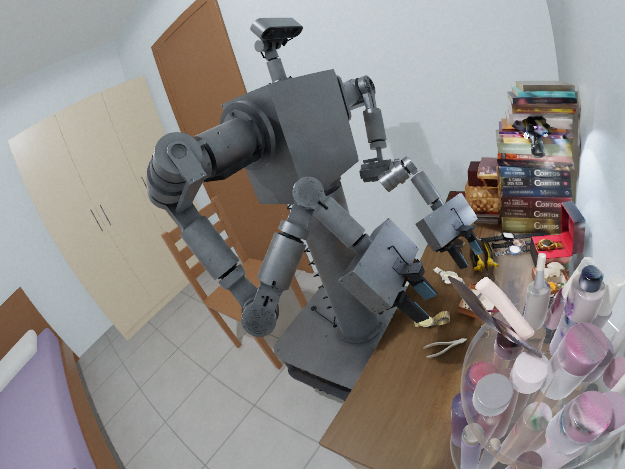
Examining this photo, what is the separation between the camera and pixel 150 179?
0.457 metres

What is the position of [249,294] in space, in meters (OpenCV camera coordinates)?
(-0.127, 0.120, 0.561)

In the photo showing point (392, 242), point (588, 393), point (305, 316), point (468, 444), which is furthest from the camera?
point (305, 316)

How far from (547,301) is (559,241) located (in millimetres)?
533

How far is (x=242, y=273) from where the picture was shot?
549 millimetres

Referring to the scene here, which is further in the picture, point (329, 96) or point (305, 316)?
point (305, 316)

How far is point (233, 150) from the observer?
548 millimetres

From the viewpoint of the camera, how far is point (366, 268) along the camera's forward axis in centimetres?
42.7

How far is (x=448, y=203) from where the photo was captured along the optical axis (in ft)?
2.164

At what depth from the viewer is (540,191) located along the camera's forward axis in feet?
2.208

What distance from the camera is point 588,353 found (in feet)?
0.522

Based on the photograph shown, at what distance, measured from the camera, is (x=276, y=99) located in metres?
0.572

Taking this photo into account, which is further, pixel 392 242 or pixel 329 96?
pixel 329 96

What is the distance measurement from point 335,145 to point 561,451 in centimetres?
78.0

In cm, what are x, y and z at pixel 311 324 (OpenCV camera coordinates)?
(-0.7, 39.1, 121.5)

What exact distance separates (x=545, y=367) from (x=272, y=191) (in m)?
0.673

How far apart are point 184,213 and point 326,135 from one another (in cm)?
40.5
